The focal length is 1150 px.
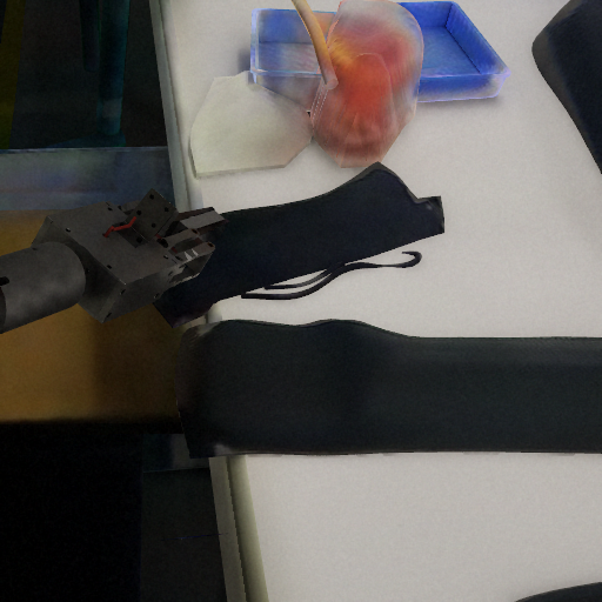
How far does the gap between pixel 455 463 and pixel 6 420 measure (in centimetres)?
52.5

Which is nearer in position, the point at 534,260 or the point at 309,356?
the point at 309,356

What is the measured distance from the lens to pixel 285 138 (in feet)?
4.15

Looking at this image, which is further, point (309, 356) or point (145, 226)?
point (309, 356)

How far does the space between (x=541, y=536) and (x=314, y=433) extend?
19.2 cm

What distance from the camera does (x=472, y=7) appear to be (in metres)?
1.62

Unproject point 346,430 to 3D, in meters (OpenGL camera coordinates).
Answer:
(0.036, -0.104, -0.916)

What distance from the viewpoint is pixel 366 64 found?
48.14 inches

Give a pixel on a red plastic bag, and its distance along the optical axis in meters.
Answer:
(361, 124), 1.238 meters

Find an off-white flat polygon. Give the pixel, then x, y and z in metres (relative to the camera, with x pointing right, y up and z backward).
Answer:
(229, 139), at (-0.077, 0.175, -1.242)

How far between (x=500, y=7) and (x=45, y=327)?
0.79m

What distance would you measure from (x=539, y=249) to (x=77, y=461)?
0.61 meters

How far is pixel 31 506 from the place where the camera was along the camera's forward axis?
55.83 inches

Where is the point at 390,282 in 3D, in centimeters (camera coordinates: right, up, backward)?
(8.6, 1.7, -109.4)

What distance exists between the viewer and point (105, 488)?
141.8cm

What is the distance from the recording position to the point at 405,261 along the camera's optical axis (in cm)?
112.3

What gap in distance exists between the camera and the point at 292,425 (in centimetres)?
91.8

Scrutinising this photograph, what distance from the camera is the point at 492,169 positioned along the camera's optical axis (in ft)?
4.17
